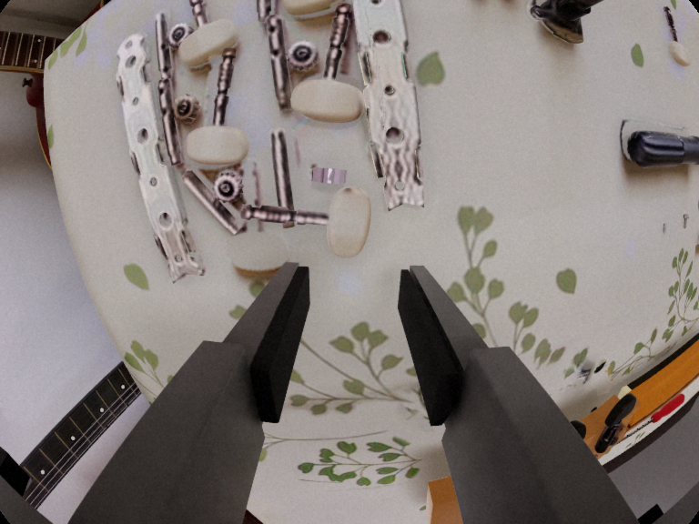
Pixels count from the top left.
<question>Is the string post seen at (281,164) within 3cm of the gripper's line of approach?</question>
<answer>No.</answer>
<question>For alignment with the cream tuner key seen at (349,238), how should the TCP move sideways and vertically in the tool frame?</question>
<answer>Left by 0.1cm, then up by 1.0cm.</answer>
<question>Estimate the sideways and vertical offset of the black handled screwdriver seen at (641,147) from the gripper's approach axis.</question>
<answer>Right by 12.4cm, then up by 5.6cm.</answer>
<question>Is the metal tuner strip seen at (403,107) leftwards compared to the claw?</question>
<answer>No.</answer>
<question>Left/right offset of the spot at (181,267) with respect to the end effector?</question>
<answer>Left by 6.7cm.</answer>
